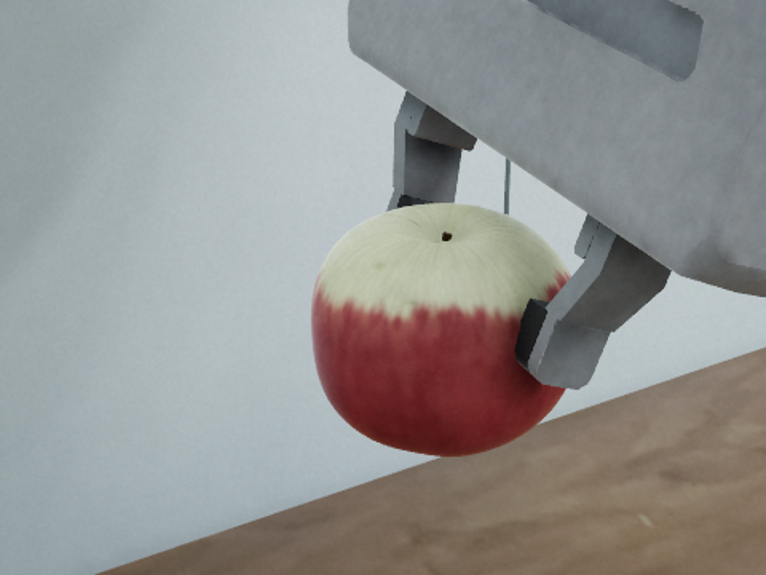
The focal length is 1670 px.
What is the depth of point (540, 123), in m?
0.42
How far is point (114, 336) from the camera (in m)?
0.68
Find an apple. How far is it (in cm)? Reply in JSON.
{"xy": [414, 376], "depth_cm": 43.2}
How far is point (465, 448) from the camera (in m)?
0.45
